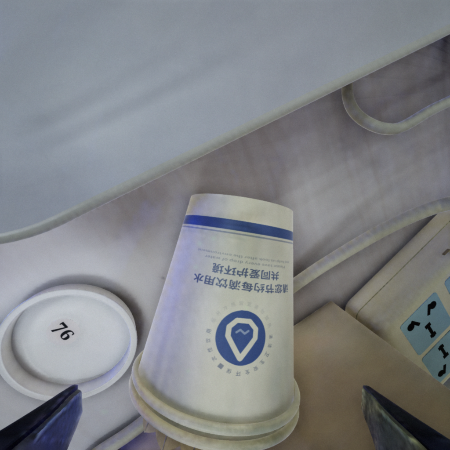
Estimate the left/right move needed to align the gripper with the white cup. Spell it out.
five millimetres to the right

In this wrist-cam shot, is the white round lid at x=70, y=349 right of the fingers?
no

In the wrist camera, up or down from the end effector centerline, how far is the white cup? Spell it out.
nine millimetres up

Does aligning the hand with the spot at x=377, y=156 involve moving right?
yes

Let me know the depth of the white round lid. Spell it out.
one hundred forty-two millimetres

Give the distance from the end effector fingertips to the spot at x=162, y=435. Spell it out.
forty-three millimetres

How far to the left or right of where the gripper is pointing is the spot at x=208, y=63? Spell it out.
four millimetres to the left

